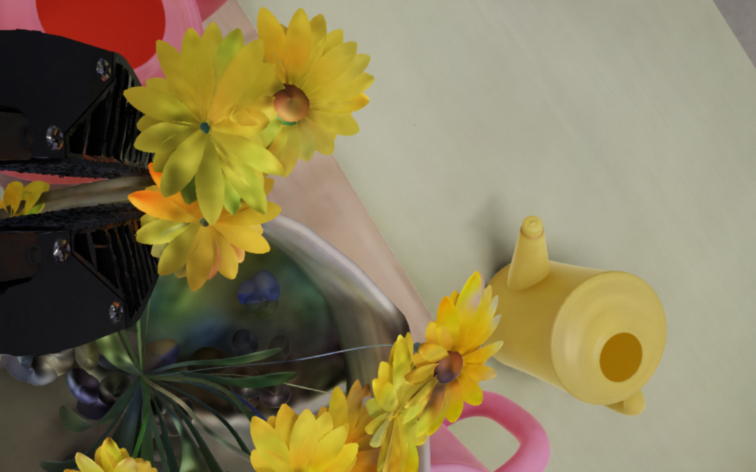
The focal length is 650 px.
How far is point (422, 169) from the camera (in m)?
0.527
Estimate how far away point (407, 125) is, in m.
0.520
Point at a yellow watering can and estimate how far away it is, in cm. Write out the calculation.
Pixel: (616, 320)
Opposite edges: (494, 275), (657, 366)
Size in pixels = √((657 - 494)² + (366 - 275)²) = 187 px
Actual size ≈ 14.2 cm
Distance from the camera = focal length · actual size / size in pixels = 650 · 14.2 / 187 = 49.4 cm
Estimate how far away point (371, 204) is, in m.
0.516
